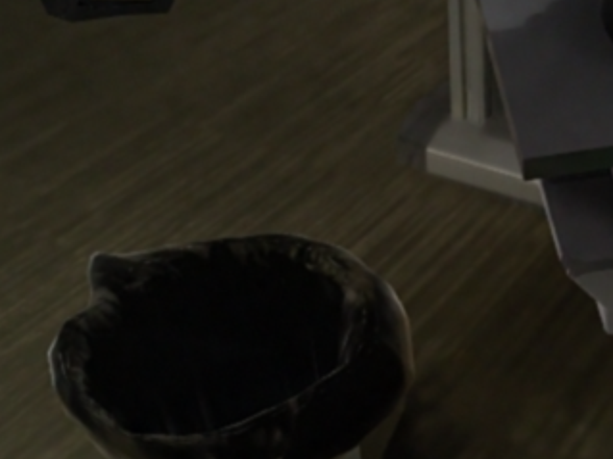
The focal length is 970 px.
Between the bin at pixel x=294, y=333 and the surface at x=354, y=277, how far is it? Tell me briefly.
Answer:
Somewhere around 0.105 m.
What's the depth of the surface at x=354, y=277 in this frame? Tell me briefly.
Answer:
Approximately 0.793 m.
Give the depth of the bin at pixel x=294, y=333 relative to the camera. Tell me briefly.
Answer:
About 0.870 m from the camera.
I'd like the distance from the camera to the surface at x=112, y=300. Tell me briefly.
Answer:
0.817 m from the camera.
